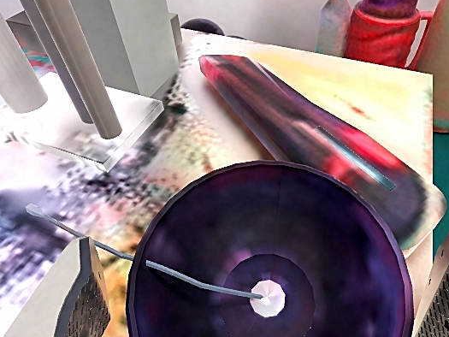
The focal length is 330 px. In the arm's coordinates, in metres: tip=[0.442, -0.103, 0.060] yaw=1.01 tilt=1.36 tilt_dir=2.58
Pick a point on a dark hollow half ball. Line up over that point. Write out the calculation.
Dark hollow half ball: pixel (278, 242)
Where the gripper would land: (266, 256)
Offset right in the picture ≈ 0.005 m
Offset up in the picture ≈ 0.005 m
Picture right, in the arm's axes = (cos(yaw), sin(yaw)) = (cos(1.01), sin(1.01)) = (0.532, 0.847)
Picture up, in the arm's axes = (-sin(yaw), cos(yaw)) = (-0.847, 0.532)
Move = offset right · picture right + offset up · picture up = 0.005 · (0.532, 0.847) + 0.005 · (-0.847, 0.532) = (-0.002, 0.007) m
Target = tip + move = (0.442, -0.103) + (-0.002, 0.007) = (0.440, -0.096) m
Distance to move = √((-0.002)² + 0.007²) = 0.007 m
Already lined up (within 0.02 m)? 0.007 < 0.02, so yes
